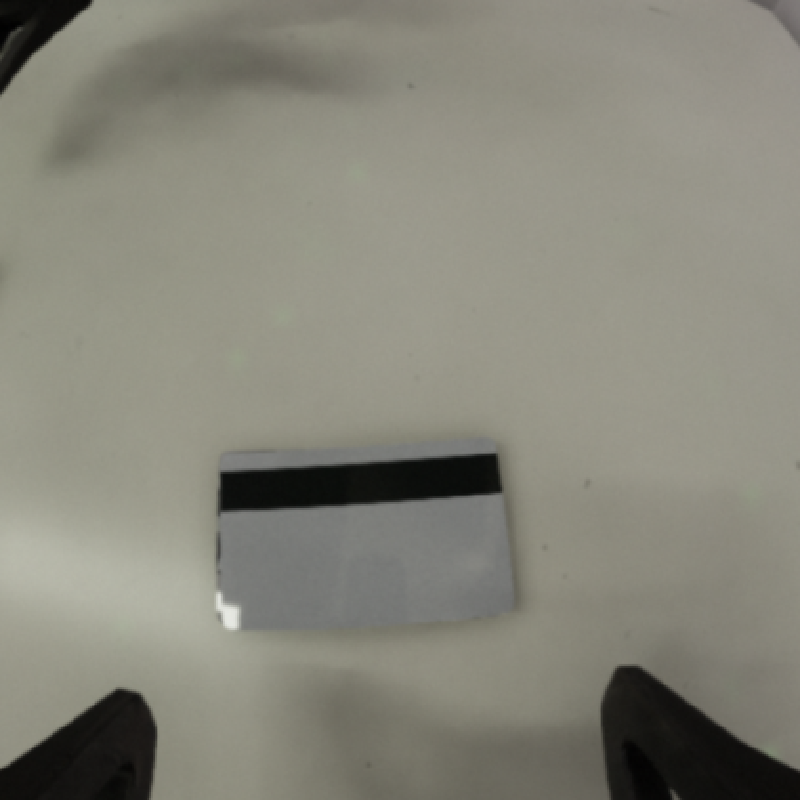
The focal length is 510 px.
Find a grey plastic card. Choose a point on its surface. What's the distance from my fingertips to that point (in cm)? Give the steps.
Where the fingertips would meet: pixel (367, 726), depth: about 8.7 cm
Grey plastic card: pixel (396, 533), depth: about 14.6 cm
Ahead = object depth - fingertip depth = 14.6 - 8.7 = 5.9 cm
Right of the fingertips: about 0.9 cm
Down from the fingertips: about -2.5 cm
Distance = sqrt(ahead^2 + right^2 + down^2) = sqrt(5.9^2 + 0.9^2 + (-2.5)^2) = 6.5 cm
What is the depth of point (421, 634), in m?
0.139
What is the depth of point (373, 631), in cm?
14.0
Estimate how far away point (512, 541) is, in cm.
14.7
